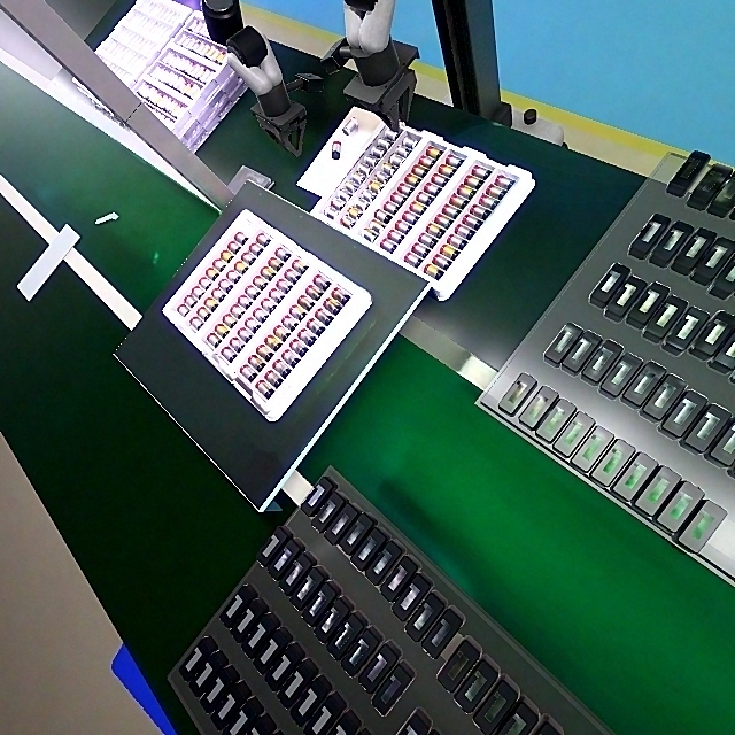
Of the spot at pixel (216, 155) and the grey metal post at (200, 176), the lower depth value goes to the grey metal post at (200, 176).
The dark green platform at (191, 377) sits 33.0 inches from the camera.
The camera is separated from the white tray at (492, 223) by 30.3 inches.
